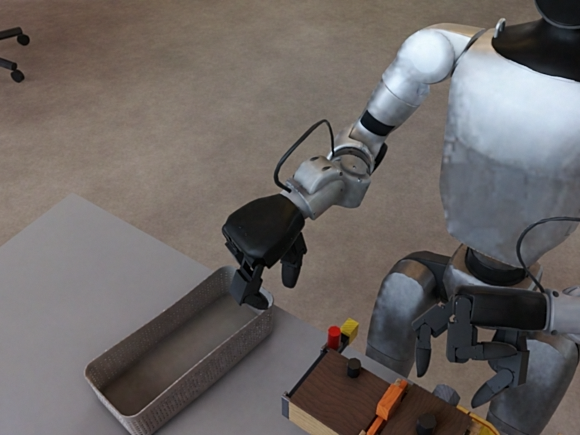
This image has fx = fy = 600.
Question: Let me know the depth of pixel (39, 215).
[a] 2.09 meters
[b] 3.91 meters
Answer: a

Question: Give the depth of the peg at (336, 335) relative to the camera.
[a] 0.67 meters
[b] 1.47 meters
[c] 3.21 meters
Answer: a

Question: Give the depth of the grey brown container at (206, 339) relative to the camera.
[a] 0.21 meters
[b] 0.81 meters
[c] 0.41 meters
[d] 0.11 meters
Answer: b

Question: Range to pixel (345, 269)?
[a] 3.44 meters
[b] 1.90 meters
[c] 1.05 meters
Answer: b

